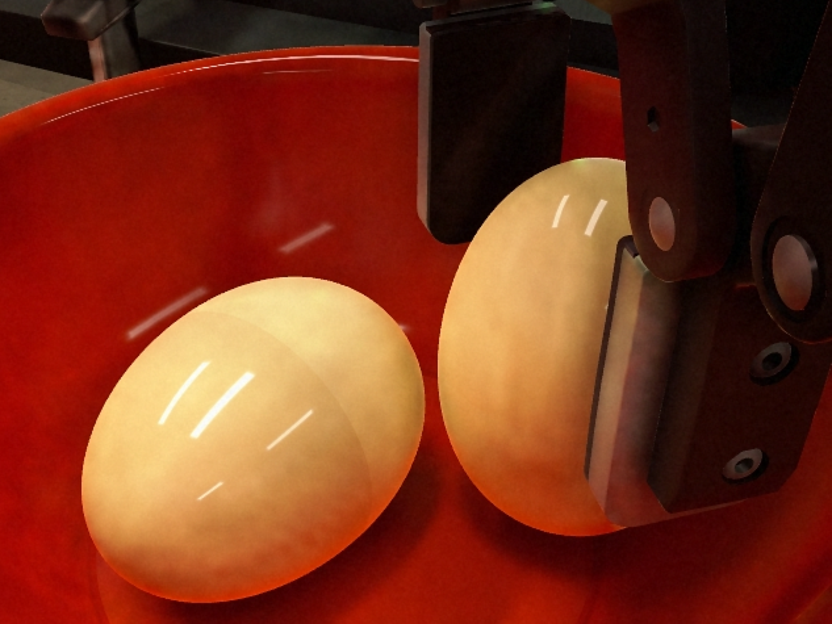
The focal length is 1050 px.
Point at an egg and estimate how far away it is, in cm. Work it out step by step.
Position in the image: (268, 456)
Opposite edges: (119, 575), (384, 310)
Size in the image = √((384 - 119)² + (575 - 310)²) = 375 px
Physical size ≈ 5.6 cm
Depth = focal length × physical size / size in the image = 1050 × 5.6 / 375 = 15.7 cm
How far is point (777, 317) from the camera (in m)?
0.08
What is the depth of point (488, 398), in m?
0.15
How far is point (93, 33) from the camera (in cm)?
29.8
